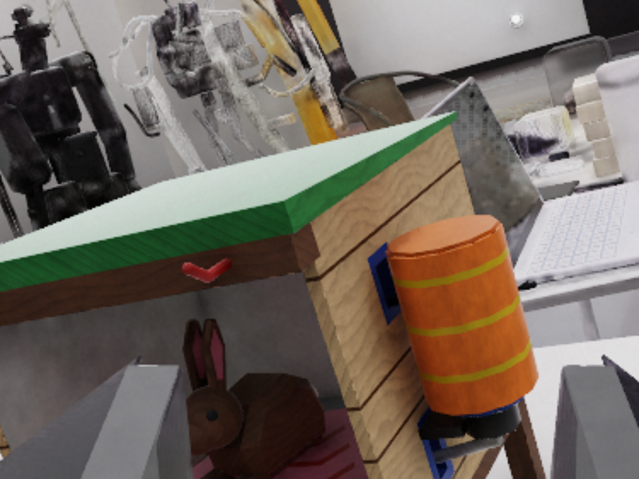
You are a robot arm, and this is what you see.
Q1. Find the distance between point 155,319 and the rabbit at pixel 246,438. In cm, please.
A1. 11.3 cm

Q2. Find the distance between the orange cylinder at pixel 452,254 and point 587,130. In cm, please.
A2. 135.3 cm

Q3. Find the distance between point 368,302 and point 559,423. In cm, please.
A3. 27.4 cm

Q4. Find the distance between point 300,186 and point 367,409. In cm, please.
A4. 8.7 cm

Q5. Where along the depth axis is point 547,469, counting from the camera, in cm?
A5. 56.5 cm

Q6. For this image, determine the depth of the rabbit at pixel 246,438. In cm, please.
A6. 47.7 cm

Q7. Could you check if the orange cylinder at pixel 452,254 is closer to the camera than 70 cm? (yes/no)
A7. Yes

Q8. For point 367,409 and point 559,423, which is farther from the camera?
A8. Point 367,409

